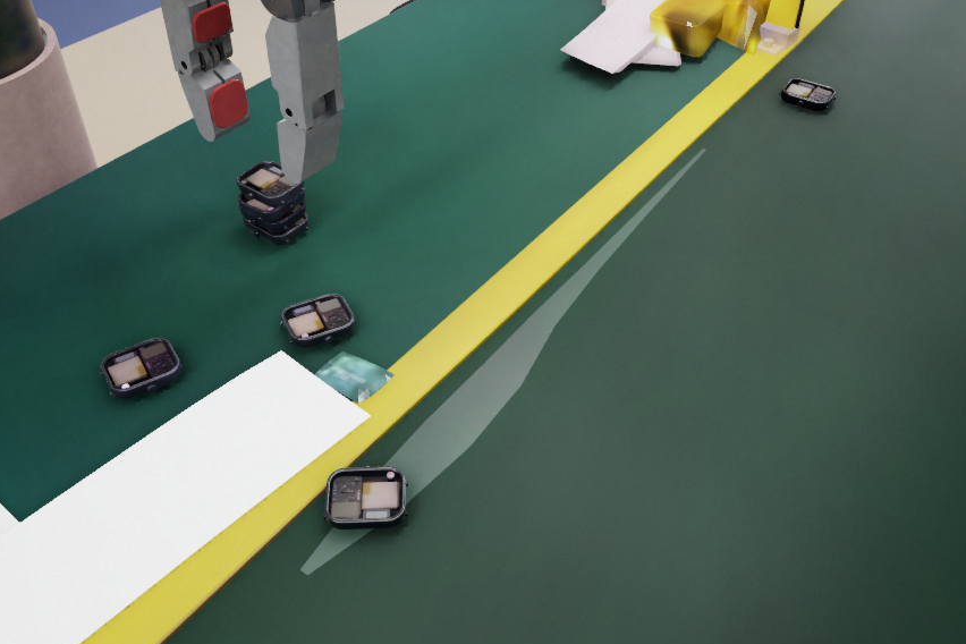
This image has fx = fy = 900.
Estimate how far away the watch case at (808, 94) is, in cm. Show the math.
Physical span: about 4.7 cm
Edge pixels: (783, 87), (832, 101)
Span in the image = sqrt((832 - 783)^2 + (101 - 87)^2) = 51 px
Depth = focal length * physical span / span in the image = 900 * 4.7 / 51 = 82.9 cm
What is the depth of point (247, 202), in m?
0.666
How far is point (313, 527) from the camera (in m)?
0.498
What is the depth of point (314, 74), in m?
0.560
